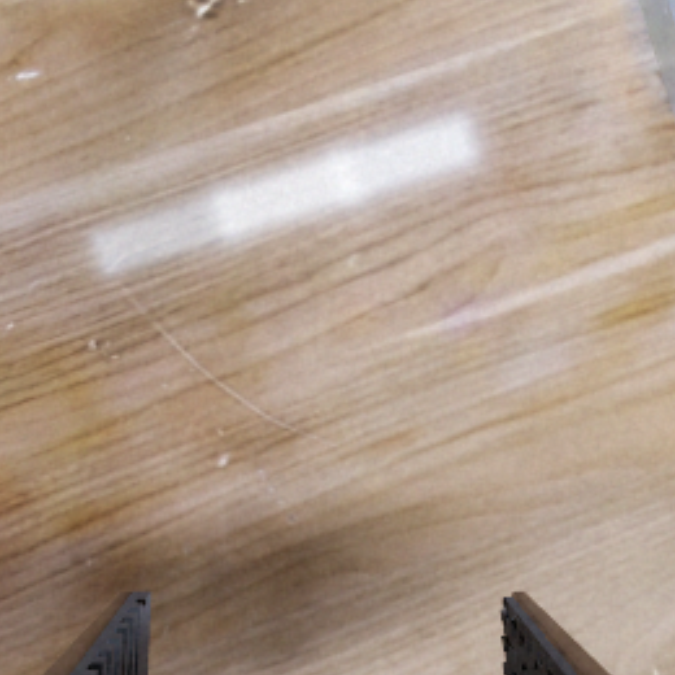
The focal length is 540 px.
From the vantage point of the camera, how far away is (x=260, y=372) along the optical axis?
9.13 inches

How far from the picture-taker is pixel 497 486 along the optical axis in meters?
0.250

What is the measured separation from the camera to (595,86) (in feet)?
0.772

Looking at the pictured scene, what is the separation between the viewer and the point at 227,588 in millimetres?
241

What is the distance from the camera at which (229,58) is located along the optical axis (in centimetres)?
21.5

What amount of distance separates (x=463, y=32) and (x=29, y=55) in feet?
0.604

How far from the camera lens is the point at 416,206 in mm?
232

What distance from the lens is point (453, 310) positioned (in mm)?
239

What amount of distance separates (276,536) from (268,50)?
0.677 ft

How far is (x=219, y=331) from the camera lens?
8.97 inches

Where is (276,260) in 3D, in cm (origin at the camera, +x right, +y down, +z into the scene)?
(-2.7, -3.4, 22.7)

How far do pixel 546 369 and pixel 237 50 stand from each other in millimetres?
193

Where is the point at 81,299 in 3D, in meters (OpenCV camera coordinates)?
(-0.107, -0.017, 0.219)

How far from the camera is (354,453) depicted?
0.790 feet

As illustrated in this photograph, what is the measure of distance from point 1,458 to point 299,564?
132 millimetres

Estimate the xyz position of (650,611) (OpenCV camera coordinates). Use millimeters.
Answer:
(138, 118, 266)

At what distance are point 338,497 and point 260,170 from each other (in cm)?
14.4

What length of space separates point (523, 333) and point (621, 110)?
0.109 metres
